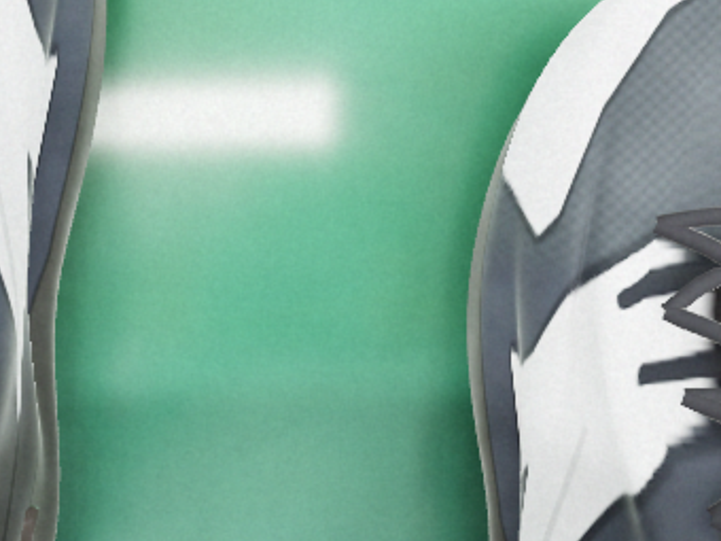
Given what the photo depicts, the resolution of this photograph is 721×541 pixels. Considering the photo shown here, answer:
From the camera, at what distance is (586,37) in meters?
0.177

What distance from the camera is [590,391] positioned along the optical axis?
165 mm

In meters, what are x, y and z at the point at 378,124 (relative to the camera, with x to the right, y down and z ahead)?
(0.003, -0.034, 0.211)

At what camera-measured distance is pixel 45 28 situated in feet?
0.544

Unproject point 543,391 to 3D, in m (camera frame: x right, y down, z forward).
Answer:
(0.034, 0.024, 0.174)

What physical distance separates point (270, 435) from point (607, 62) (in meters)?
0.114

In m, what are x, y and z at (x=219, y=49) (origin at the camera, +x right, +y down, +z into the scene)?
(-0.033, -0.051, 0.206)

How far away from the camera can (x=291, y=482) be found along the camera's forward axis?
0.222 meters

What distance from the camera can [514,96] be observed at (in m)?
0.213

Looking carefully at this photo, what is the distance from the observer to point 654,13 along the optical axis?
0.170 meters

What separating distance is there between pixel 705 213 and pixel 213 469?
126 millimetres

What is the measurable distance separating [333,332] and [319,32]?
7.0 cm

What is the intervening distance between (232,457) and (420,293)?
0.063 meters

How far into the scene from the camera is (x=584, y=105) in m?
0.174

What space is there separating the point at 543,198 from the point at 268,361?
0.257ft

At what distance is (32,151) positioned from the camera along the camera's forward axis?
163 millimetres

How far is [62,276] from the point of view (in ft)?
0.688
